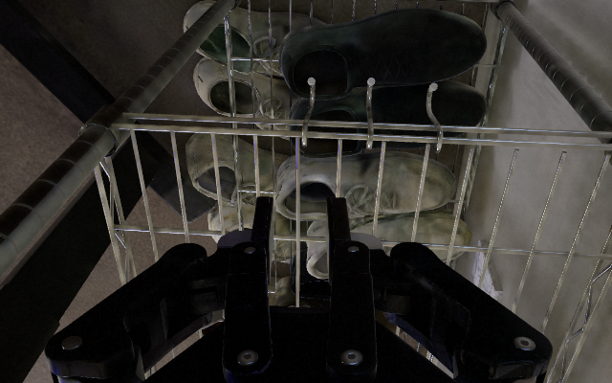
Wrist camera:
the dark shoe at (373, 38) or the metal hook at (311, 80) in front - The metal hook
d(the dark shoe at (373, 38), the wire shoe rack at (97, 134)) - 43.2 centimeters
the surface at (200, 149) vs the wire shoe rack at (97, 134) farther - The surface at (200, 149)
